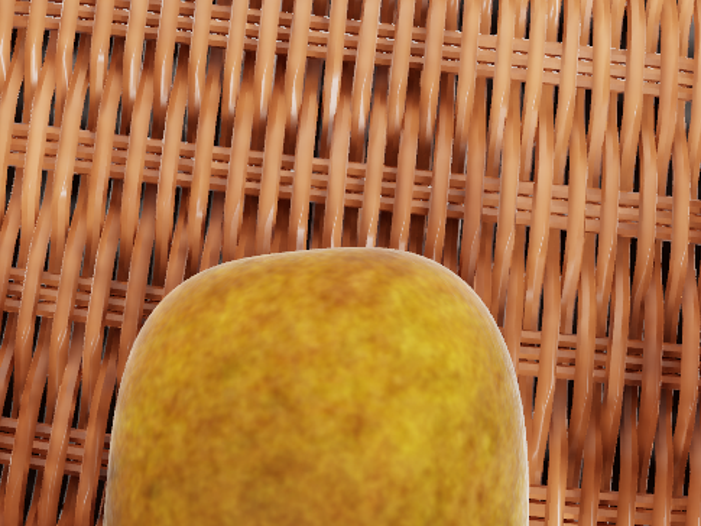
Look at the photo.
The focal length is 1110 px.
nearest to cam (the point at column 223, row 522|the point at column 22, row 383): the point at column 223, row 522
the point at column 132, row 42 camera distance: 18cm
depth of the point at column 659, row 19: 18cm
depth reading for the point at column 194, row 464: 13cm
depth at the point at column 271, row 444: 12cm
